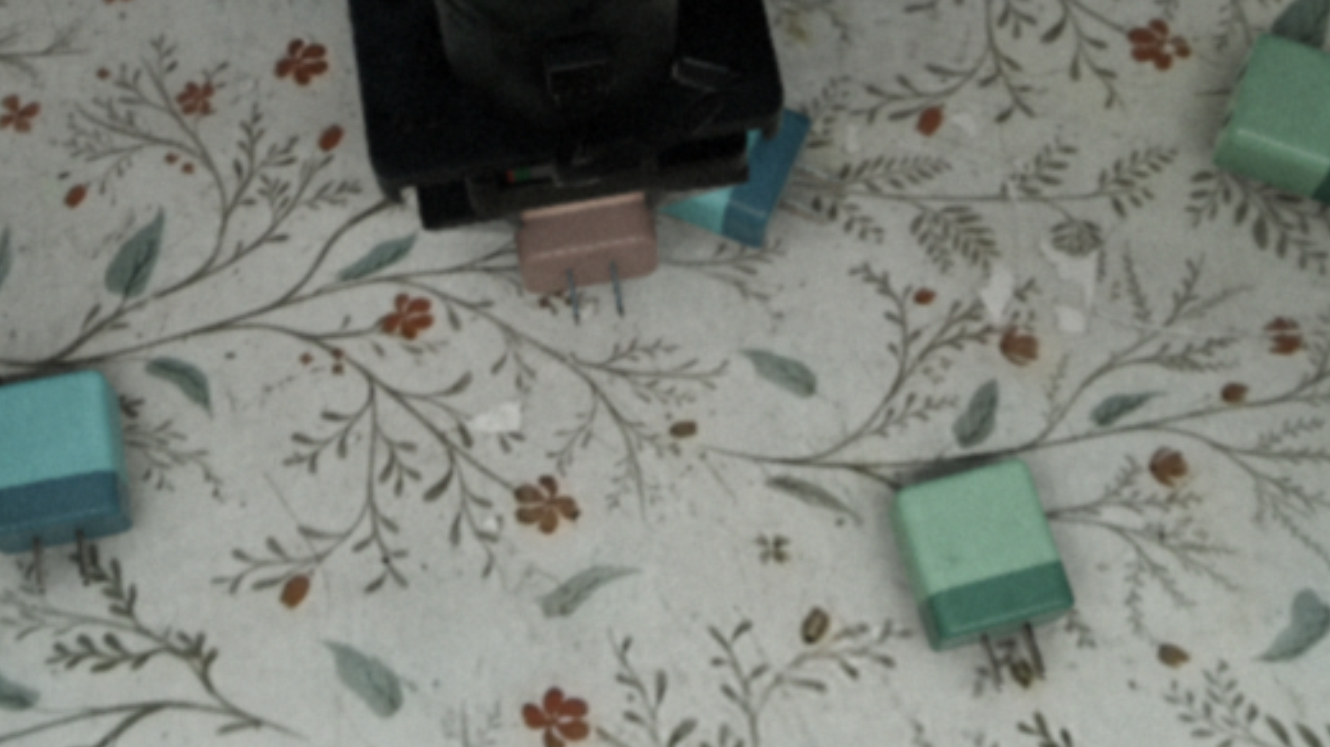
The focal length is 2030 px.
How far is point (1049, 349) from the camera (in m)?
0.63
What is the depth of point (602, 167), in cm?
43.4
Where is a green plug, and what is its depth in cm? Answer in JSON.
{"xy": [1277, 124], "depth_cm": 62.3}
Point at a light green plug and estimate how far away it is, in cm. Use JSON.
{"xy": [950, 551], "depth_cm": 57.8}
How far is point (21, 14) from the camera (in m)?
0.68
